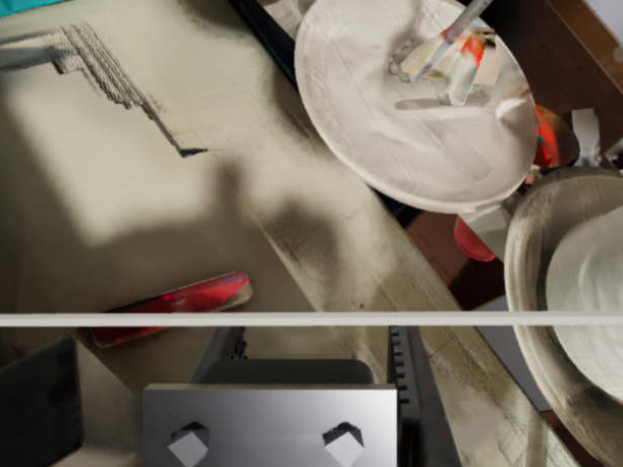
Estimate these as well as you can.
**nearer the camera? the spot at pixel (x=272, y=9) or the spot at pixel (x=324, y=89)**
The spot at pixel (x=324, y=89).

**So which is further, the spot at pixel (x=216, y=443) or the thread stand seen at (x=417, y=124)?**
The thread stand seen at (x=417, y=124) sits farther back.

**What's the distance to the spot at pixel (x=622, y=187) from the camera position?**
I'd estimate 215 millimetres.

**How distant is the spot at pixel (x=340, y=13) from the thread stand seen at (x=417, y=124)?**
Just about 67 millimetres.

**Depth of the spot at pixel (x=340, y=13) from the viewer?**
The camera is 237 millimetres from the spot at pixel (x=340, y=13).

